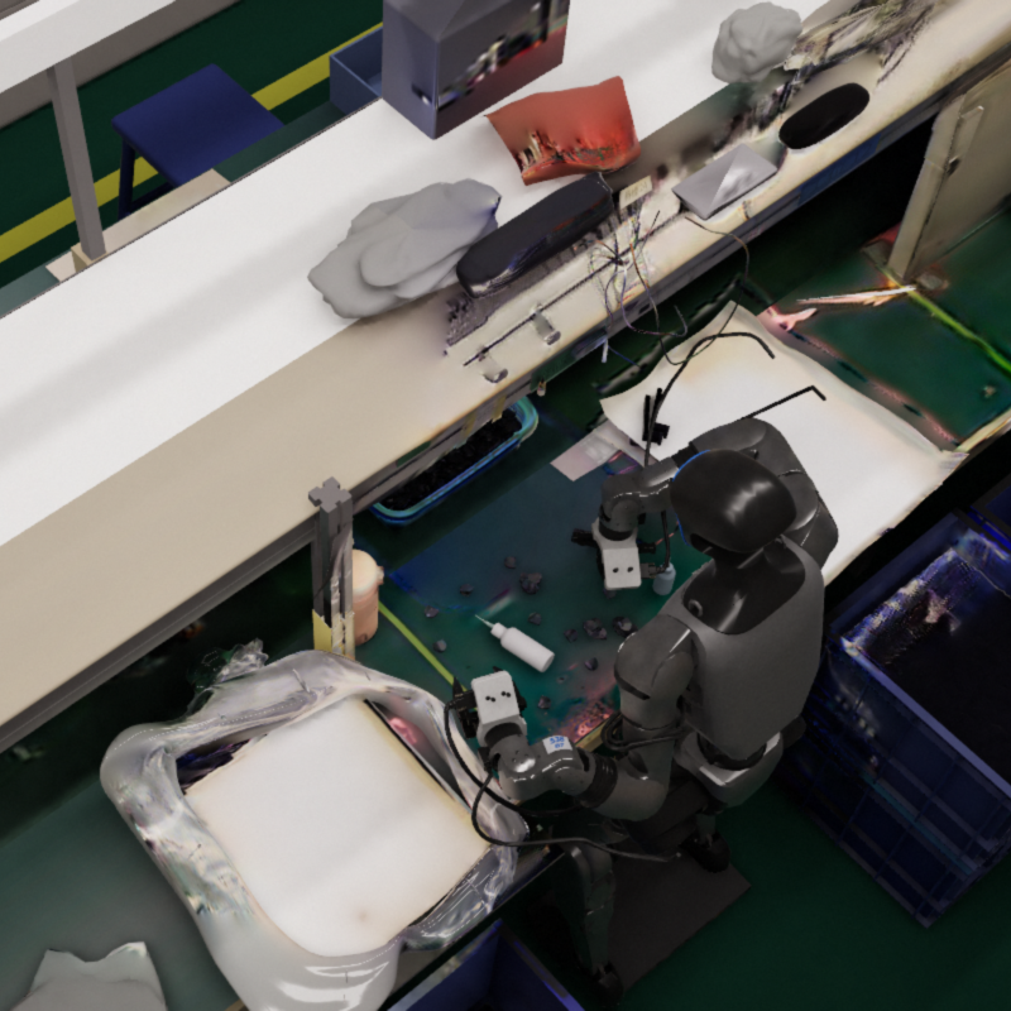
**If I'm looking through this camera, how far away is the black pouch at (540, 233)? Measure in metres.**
Roughly 2.24 metres

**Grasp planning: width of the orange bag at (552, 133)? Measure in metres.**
Roughly 0.18 metres

